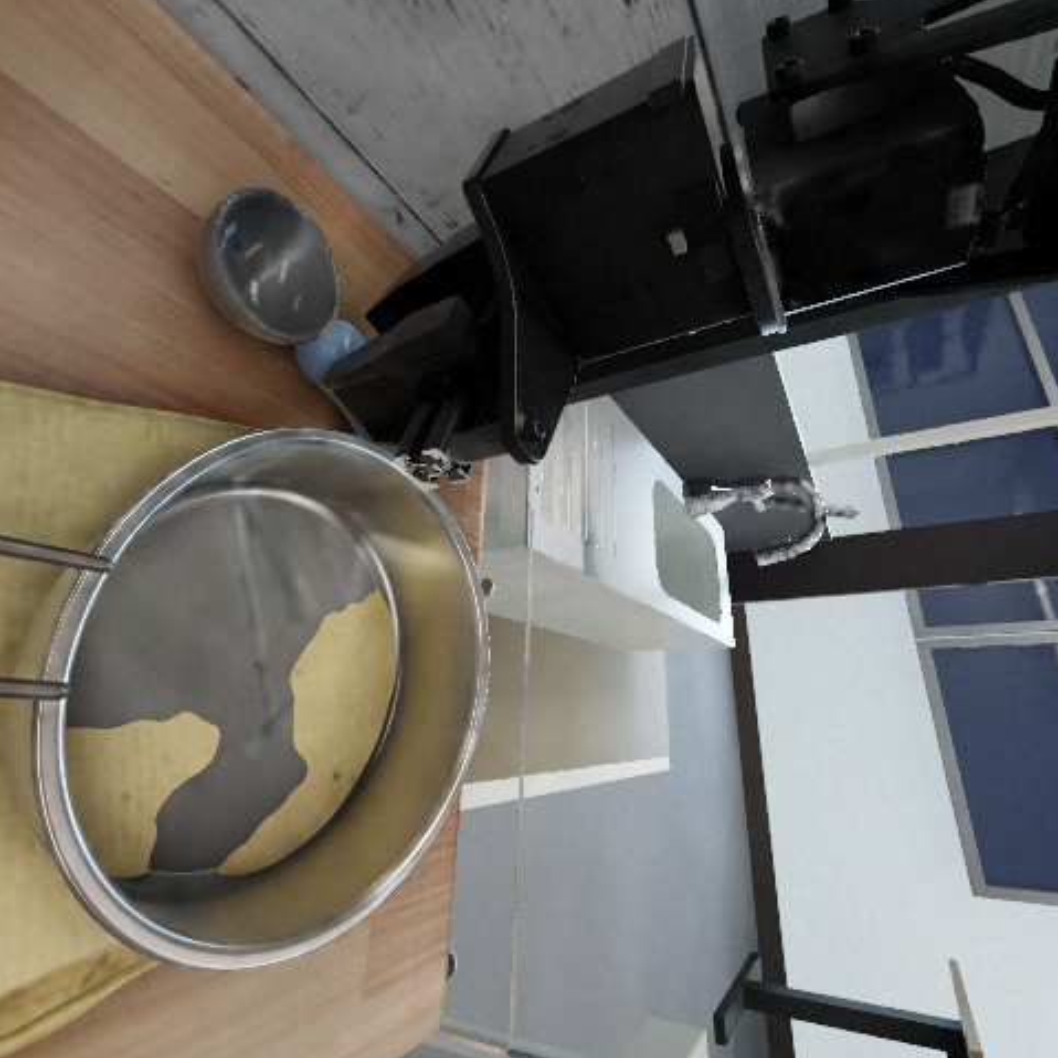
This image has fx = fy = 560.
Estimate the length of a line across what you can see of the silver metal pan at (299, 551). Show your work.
Physical span: about 7.8 cm
Edge pixels: (146, 488), (247, 971)
Span in pixels = sqrt((247 - 146)^2 + (971 - 488)^2) = 493 px
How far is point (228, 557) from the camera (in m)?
0.125
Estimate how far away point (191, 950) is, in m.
0.083
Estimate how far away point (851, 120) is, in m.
0.099
